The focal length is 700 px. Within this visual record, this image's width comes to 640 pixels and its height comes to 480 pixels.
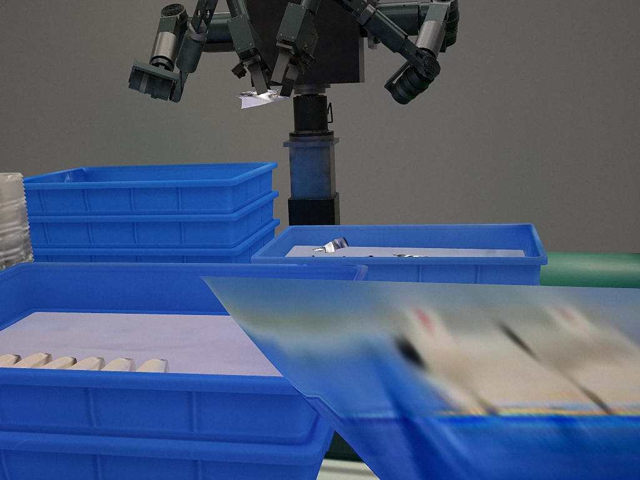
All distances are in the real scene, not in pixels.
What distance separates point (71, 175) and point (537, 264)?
3.924ft

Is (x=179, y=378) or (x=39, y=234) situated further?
(x=39, y=234)

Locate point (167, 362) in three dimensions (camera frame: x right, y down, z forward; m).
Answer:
(-0.183, 0.147, 0.840)

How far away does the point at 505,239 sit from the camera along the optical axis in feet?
5.381

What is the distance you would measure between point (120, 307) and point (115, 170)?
85.7 centimetres

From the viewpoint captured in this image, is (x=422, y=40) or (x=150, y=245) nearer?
(x=150, y=245)

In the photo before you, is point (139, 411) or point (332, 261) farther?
point (332, 261)

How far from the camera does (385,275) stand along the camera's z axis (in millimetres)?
1374

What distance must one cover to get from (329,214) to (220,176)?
15.57 inches

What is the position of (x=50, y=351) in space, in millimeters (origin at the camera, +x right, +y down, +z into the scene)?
(-359, 149, 931)

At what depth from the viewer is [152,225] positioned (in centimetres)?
148.3

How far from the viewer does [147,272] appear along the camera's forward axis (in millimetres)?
1076

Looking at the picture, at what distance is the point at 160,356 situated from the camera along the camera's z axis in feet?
2.949

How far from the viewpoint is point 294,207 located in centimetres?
207.1

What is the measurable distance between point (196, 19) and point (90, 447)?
3.970ft

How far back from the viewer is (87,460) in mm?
705

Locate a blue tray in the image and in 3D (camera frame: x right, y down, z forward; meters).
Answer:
(169,418), at (-0.147, 0.174, 0.680)

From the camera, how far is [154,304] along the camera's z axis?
1081 millimetres
